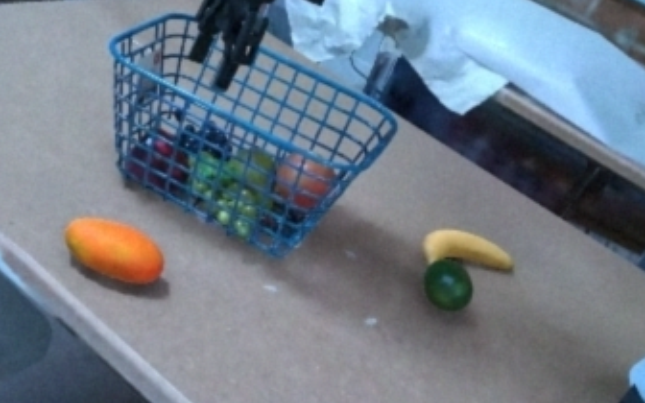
Input: Please verify whether the lens is less than 200 centimeters from the basket seen at column 144, row 73. True or false?
Output: true
Input: Estimate how far from the lens the banana seen at column 471, row 244 is.
Output: 129.3 centimeters
Input: How far does the orange fruit seen at column 123, row 242 lie from the point of view of this shot?
Output: 94.3 centimeters
